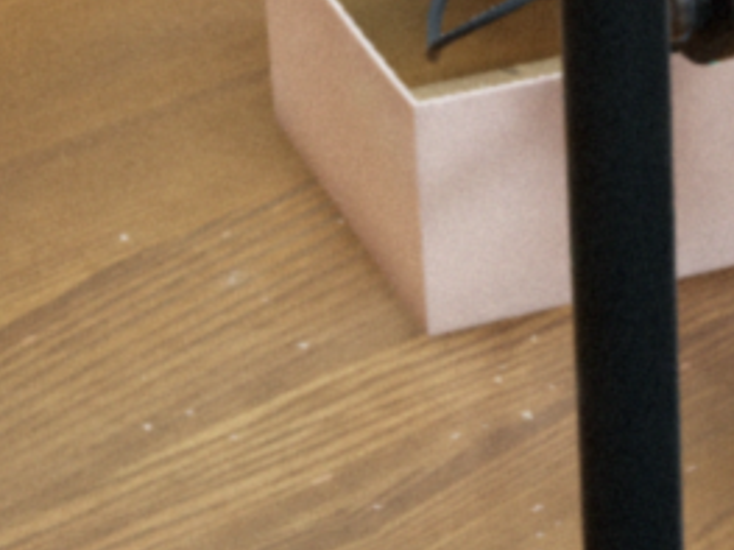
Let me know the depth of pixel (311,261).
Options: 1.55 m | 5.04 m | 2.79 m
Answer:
1.55 m
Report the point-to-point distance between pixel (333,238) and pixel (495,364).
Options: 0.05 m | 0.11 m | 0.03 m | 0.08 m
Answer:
0.11 m
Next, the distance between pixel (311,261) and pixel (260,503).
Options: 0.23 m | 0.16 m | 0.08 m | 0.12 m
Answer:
0.16 m
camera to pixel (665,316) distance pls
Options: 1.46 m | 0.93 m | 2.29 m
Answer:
0.93 m
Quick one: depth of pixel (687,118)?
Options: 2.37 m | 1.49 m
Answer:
1.49 m
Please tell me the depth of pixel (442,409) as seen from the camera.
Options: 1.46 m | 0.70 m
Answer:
1.46 m
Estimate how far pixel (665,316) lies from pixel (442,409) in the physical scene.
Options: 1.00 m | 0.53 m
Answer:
0.53 m
